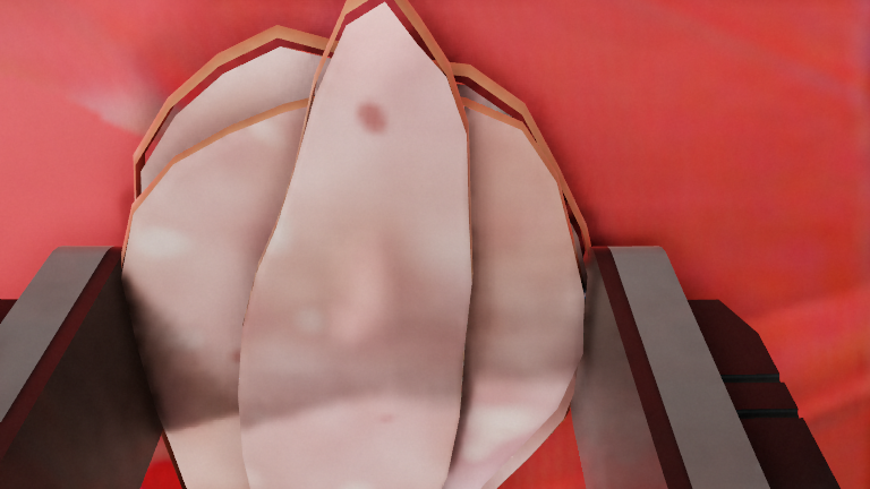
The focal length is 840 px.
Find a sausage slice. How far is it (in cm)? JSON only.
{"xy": [382, 151], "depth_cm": 6.6}
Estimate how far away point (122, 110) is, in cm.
8.2
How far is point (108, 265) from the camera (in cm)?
7.6
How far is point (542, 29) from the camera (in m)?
0.078
